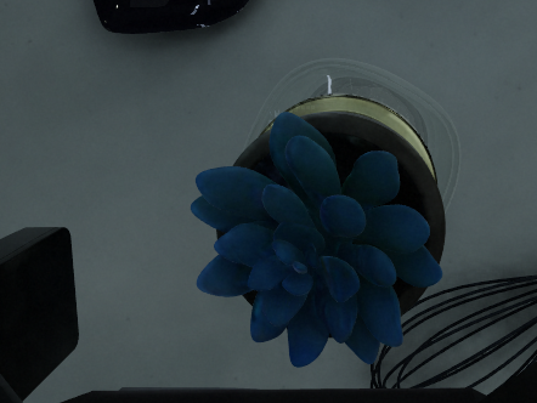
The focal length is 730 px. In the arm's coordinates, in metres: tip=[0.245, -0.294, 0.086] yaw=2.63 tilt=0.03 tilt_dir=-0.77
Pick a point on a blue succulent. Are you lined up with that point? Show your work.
Blue succulent: at (354, 249)
Going straight down, the gripper lands at: (342, 224)
Offset right in the picture ≈ 0.002 m
Offset up in the picture ≈ -0.008 m
Picture right, in the arm's axes = (cos(yaw), sin(yaw)) = (cos(2.63), sin(2.63)) = (-0.872, 0.490)
Picture up, in the arm's axes = (-sin(yaw), cos(yaw)) = (-0.490, -0.872)
Move = offset right × picture right + offset up × picture up = 0.002 × (-0.872, 0.490) + (-0.008) × (-0.490, -0.872) = (0.002, 0.008) m
Goal = tip + move = (0.245, -0.294) + (0.002, 0.008) = (0.247, -0.286) m
Distance to move = √(0.002² + 0.008²) = 0.008 m
Lined up (within 0.02 m)? 0.008 < 0.02, so yes
